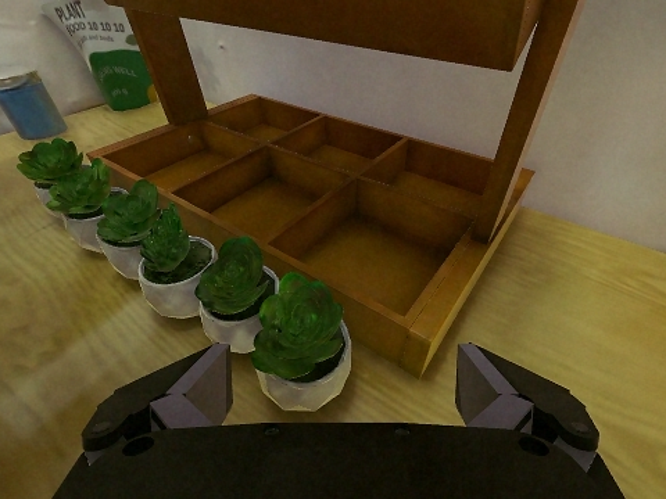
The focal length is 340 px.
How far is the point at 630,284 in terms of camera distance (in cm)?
29.3

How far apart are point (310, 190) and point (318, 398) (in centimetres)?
26.0

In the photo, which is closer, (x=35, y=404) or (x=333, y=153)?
(x=35, y=404)

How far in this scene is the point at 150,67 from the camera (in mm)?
410

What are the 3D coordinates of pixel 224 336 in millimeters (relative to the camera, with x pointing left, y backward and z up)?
(73, -231, -59)

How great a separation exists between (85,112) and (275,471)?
0.77 meters

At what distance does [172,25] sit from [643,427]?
1.891 feet

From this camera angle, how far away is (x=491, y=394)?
100 mm

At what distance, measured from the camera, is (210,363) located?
0.12 metres

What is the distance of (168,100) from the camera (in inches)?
17.16

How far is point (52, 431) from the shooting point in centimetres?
22.4

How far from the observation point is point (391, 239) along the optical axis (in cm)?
34.2

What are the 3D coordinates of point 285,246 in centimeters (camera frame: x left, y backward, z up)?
(4.1, -29.7, 0.3)

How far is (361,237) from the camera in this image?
0.34 metres

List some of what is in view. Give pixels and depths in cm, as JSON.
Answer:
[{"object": "green succulent", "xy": [300, 351], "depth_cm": 20.0}, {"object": "blue tin", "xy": [43, 118], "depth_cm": 53.6}]

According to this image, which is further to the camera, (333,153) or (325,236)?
(333,153)

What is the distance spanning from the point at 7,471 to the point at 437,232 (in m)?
0.35

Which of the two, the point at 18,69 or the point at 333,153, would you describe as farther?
the point at 18,69
